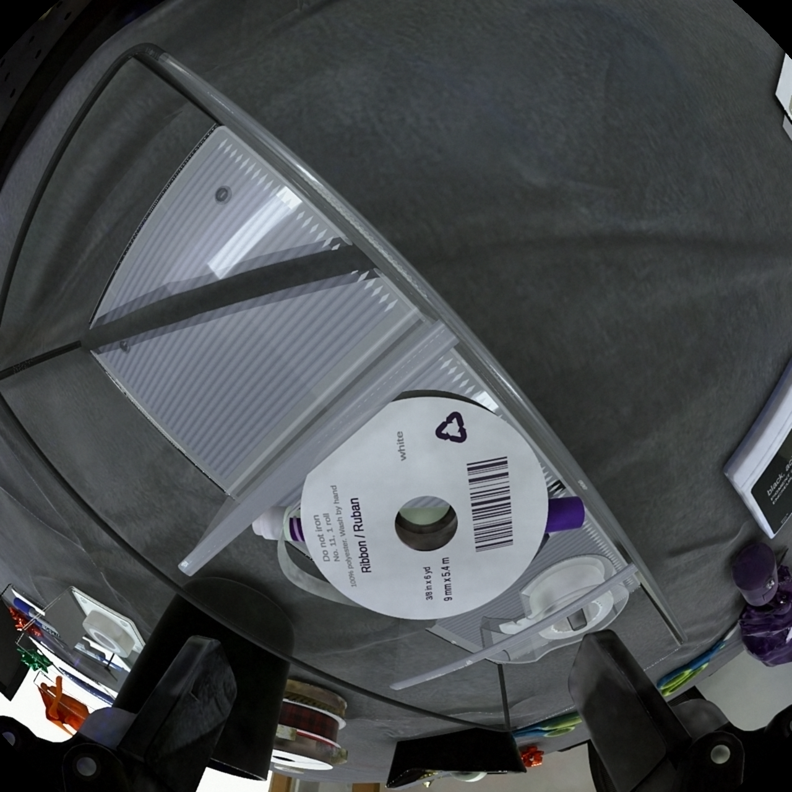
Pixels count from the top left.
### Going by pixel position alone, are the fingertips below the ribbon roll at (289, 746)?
no

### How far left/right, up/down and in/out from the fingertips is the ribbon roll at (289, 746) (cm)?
8.2 cm left, 20.8 cm down and 7.1 cm forward

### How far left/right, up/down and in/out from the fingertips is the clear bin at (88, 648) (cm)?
24.7 cm left, 14.4 cm down and 6.6 cm forward

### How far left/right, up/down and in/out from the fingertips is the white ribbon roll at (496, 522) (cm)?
3.1 cm right, 2.0 cm up and 3.4 cm forward

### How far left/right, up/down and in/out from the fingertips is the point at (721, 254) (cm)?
13.7 cm right, 12.1 cm up and 3.6 cm forward

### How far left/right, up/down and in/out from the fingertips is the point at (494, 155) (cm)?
3.1 cm right, 14.1 cm up and 3.6 cm forward

